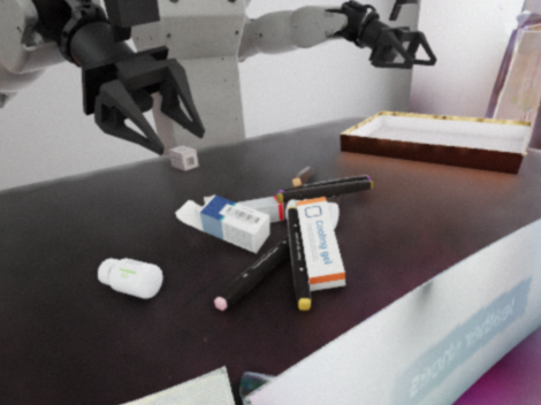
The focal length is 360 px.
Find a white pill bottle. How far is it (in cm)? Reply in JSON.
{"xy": [130, 277], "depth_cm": 33.3}
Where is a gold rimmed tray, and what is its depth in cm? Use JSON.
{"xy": [412, 139], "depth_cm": 78.8}
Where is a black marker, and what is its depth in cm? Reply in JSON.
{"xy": [303, 303], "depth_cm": 31.7}
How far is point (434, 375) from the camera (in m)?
0.21
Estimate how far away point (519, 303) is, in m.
0.26
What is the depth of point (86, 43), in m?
0.38
